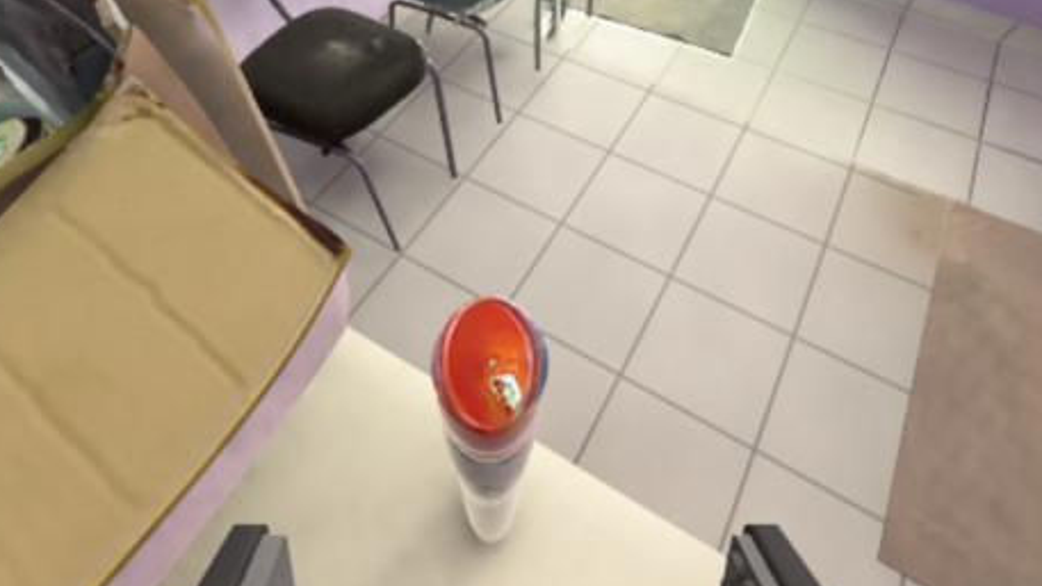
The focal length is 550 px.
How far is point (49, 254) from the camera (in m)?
0.173
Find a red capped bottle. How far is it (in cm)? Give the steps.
Pixel: (484, 413)
Endpoints: (442, 419), (537, 419)
Size in pixels = 537 − 442 = 95 px
Physical size ≈ 2.8 cm
Distance from the camera = focal length × physical size ÷ size in pixels = 550 × 2.8 ÷ 95 = 16.2 cm
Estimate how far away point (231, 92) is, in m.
0.264
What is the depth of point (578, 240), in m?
1.621
